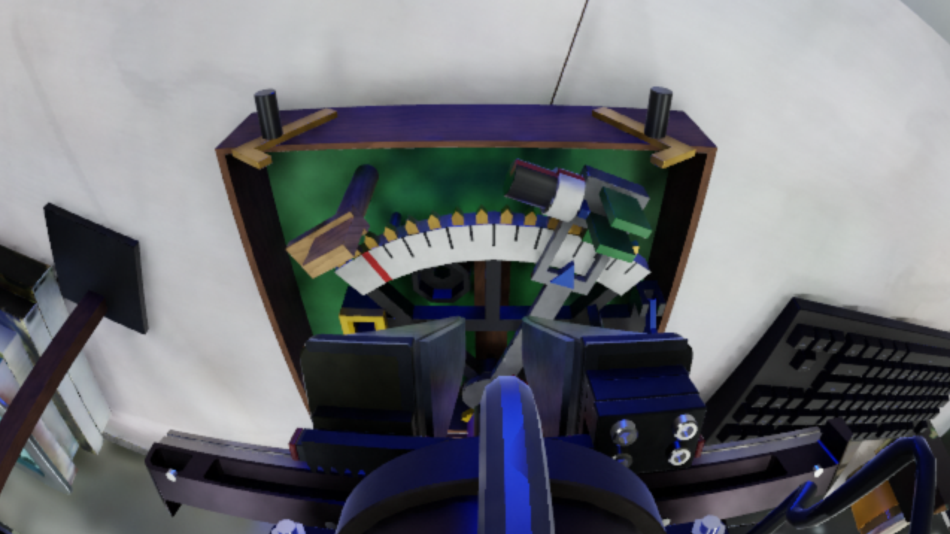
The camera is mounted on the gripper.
Horizontally, the white book near (x=2, y=345) is offset from the gripper to the left.
Relative to the camera, the surface at (x=319, y=212) sits at a depth of twenty-five centimetres.
From the hand's current position, the surface at (x=579, y=100) is to the right.
To line the gripper up with the surface at (x=90, y=342), it needs to move thirty-five centimetres to the left.
